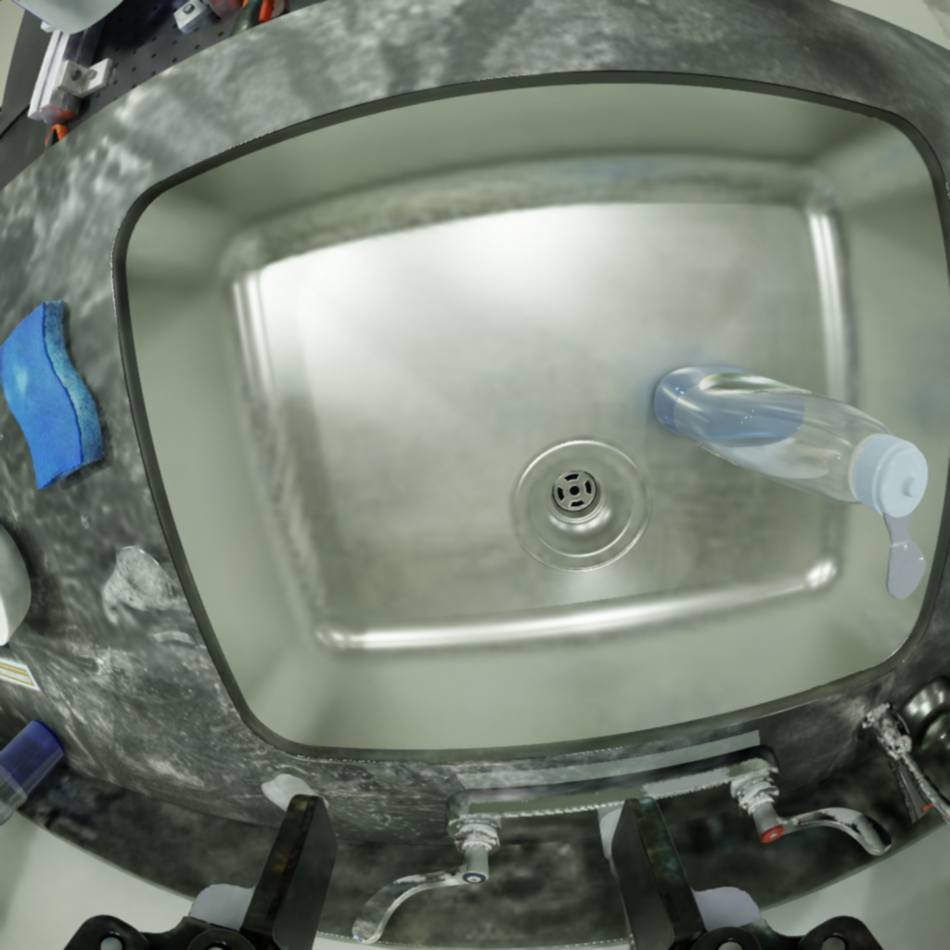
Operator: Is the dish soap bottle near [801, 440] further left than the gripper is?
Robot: no
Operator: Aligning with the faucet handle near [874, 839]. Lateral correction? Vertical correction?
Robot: right by 28.3 centimeters, down by 19.5 centimeters
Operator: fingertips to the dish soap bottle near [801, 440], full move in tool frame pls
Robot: right by 14.1 centimeters, up by 7.3 centimeters, forward by 9.9 centimeters
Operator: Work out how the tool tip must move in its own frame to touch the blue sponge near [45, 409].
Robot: left by 27.1 centimeters, up by 9.1 centimeters, forward by 14.4 centimeters
